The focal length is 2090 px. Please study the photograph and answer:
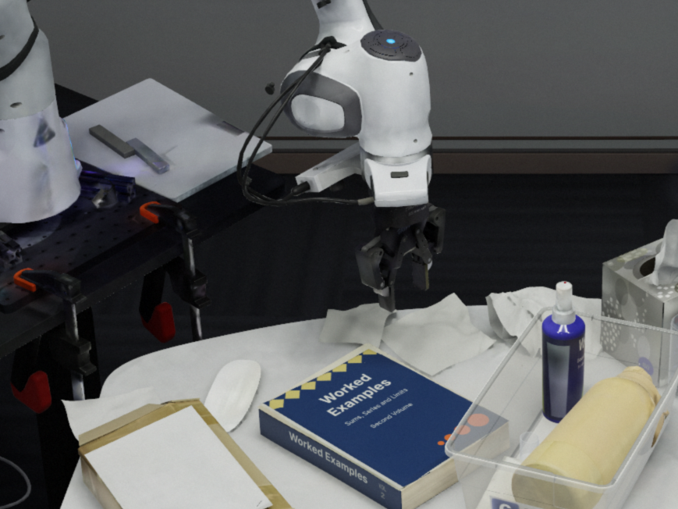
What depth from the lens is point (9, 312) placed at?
8.339ft

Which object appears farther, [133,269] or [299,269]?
[299,269]

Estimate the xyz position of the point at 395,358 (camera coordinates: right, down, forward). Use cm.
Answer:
(7.0, 12.9, 258.9)

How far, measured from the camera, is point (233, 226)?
14.529 ft

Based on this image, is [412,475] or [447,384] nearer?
[412,475]

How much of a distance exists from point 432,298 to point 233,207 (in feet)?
4.78

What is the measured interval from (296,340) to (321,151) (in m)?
1.90

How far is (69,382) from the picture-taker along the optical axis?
2.77 meters

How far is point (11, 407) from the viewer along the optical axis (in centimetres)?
387.9

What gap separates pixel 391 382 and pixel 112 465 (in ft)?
1.19

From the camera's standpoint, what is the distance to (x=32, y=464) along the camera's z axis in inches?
146.49

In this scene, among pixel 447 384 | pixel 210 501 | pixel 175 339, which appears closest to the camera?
pixel 210 501

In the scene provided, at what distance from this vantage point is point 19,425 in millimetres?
3828

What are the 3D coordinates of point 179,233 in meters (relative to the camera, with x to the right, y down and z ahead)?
(-0.204, -0.028, 2.687)

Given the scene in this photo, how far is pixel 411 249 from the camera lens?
2572mm

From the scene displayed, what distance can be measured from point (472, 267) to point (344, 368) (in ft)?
5.58
